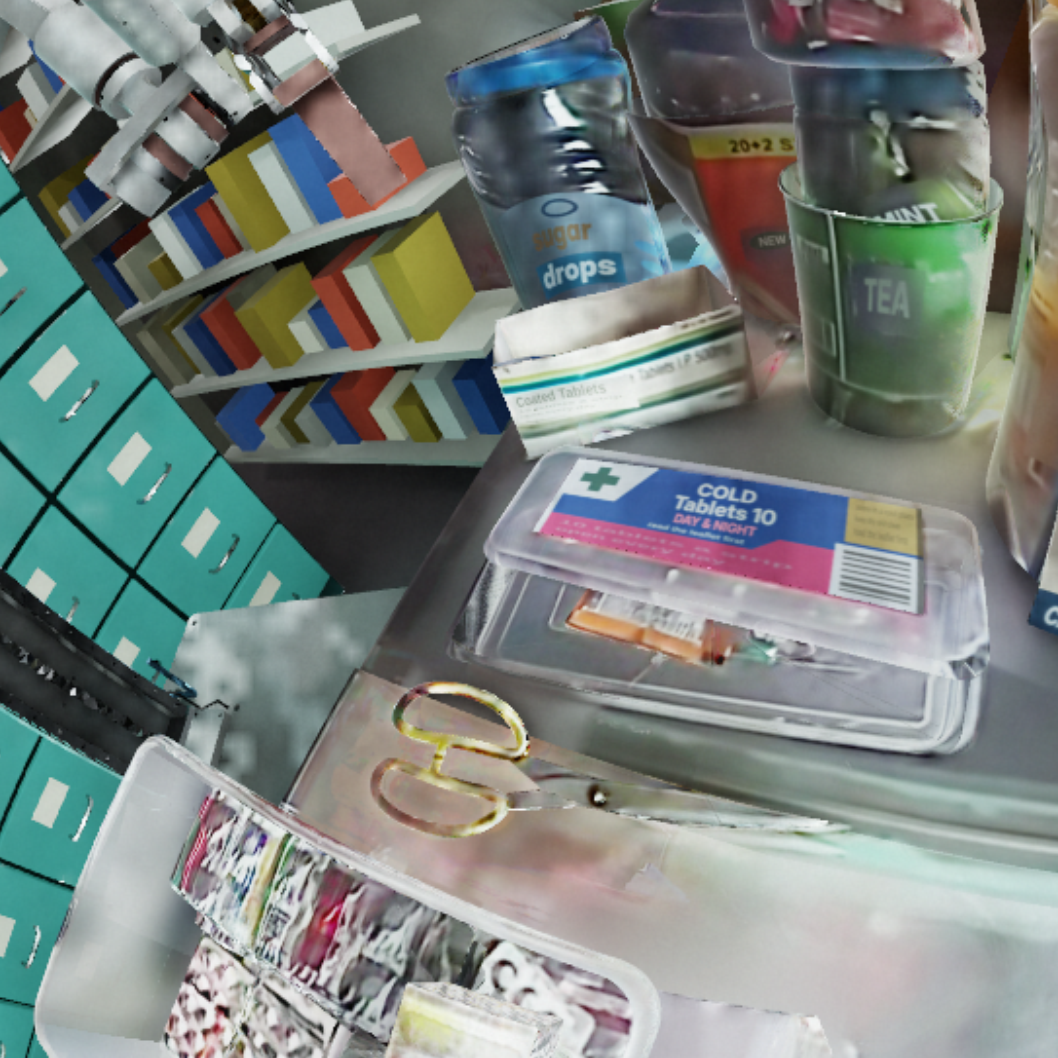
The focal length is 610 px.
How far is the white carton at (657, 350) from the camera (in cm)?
34.8
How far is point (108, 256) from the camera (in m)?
1.185
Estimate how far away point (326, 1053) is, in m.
0.176
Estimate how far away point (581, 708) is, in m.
0.268
